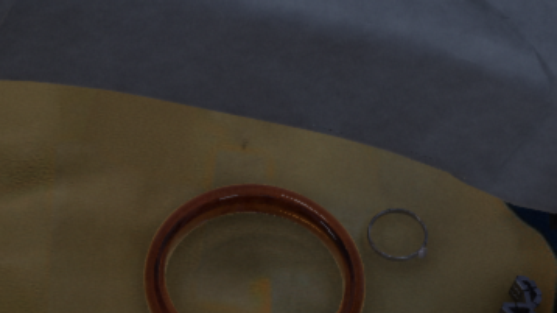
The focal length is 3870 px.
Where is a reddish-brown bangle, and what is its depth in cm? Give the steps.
Position in the image: (243, 193)
Edge pixels: (143, 282), (365, 282)
Size in the image = 365 - 143 = 222 px
Physical size ~ 7.5 cm
Distance from the camera = focal length * physical size / size in the image = 3870 * 7.5 / 222 = 130.7 cm
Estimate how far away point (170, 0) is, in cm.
89.6
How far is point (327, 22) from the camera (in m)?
0.906
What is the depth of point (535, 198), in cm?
95.3
